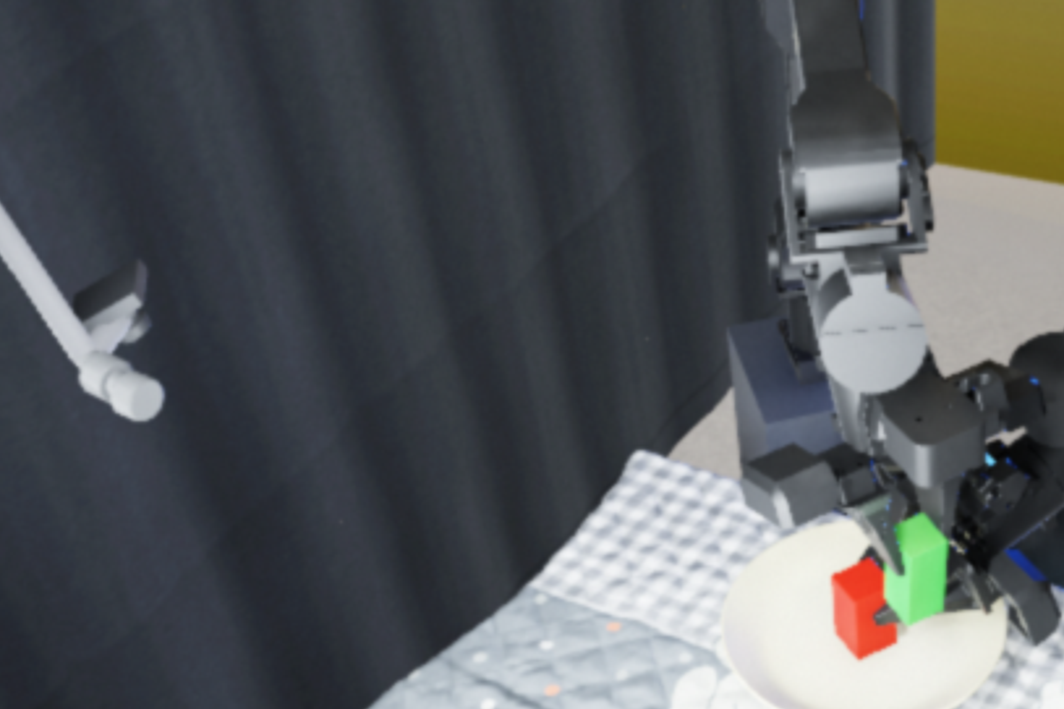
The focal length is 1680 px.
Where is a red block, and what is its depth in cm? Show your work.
Position in the image: (853, 584)
Edges: (852, 565), (870, 653)
Apparent size = sqrt((870 - 852)^2 + (653 - 565)^2) = 90 px
Physical size: about 6.5 cm
Distance = focal length * physical size / apparent size = 1680 * 6.5 / 90 = 121.3 cm
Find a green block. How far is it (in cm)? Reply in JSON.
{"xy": [911, 587], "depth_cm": 104.5}
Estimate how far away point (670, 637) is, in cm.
120.2
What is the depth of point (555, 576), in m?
1.26
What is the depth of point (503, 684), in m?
1.18
